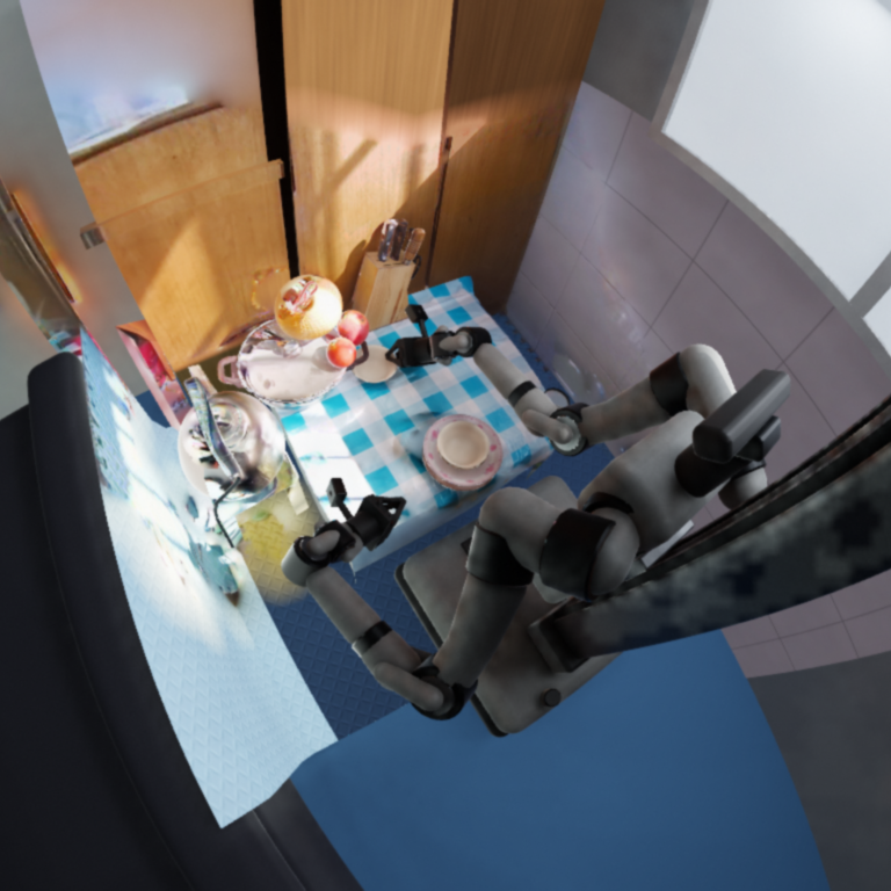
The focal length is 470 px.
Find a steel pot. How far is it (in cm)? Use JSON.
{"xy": [236, 369], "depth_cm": 106.6}
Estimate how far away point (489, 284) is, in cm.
145.5
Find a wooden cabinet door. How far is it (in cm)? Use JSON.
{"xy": [535, 75], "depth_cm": 79.4}
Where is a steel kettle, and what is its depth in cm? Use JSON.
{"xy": [232, 458], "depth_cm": 88.8}
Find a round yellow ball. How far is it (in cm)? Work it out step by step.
Position in the image: (313, 306)
Endpoints: (274, 307), (341, 307)
Apparent span = 341 − 274 = 67 px
Real span ≈ 14.9 cm
Depth = focal length × real span / apparent span = 470 × 14.9 / 67 = 104.5 cm
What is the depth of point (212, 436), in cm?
83.8
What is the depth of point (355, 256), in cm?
107.2
